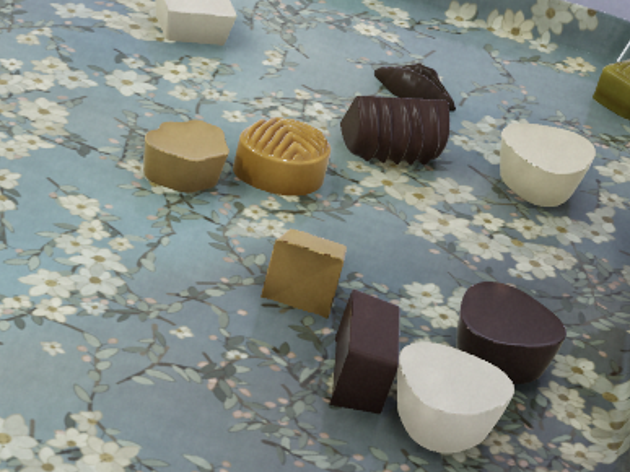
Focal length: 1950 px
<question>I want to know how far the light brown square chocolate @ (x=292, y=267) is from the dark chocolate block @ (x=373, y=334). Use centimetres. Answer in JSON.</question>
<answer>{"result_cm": 4.4}</answer>
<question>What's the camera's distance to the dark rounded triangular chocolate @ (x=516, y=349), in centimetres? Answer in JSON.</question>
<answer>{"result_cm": 56.6}</answer>
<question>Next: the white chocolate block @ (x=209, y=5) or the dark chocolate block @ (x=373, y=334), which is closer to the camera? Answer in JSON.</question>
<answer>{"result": "dark chocolate block"}</answer>
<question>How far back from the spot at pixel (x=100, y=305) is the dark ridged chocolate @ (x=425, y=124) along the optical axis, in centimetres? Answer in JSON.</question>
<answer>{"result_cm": 11.2}</answer>
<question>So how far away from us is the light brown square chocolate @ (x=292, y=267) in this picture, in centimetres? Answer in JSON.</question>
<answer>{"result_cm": 58.2}</answer>
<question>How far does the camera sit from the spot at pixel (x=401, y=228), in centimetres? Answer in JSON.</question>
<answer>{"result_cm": 64.1}</answer>
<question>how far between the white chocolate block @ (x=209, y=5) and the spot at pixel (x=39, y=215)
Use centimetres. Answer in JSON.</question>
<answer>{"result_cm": 15.9}</answer>
